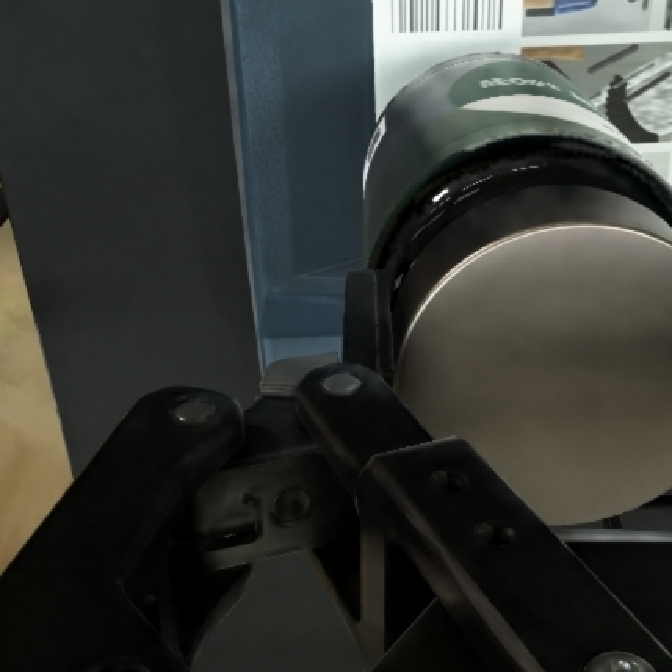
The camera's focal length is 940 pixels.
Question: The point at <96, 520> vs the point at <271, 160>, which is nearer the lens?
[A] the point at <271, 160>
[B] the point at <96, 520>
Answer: [B] the point at <96, 520>

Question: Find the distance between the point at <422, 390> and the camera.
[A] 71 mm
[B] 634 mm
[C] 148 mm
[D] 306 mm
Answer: [C] 148 mm

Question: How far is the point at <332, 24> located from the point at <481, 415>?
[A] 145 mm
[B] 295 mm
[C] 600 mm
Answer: [A] 145 mm

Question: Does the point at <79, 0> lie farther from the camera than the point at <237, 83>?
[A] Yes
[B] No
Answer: [A] Yes

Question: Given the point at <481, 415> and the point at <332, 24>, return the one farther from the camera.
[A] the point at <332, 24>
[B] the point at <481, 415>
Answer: [A] the point at <332, 24>

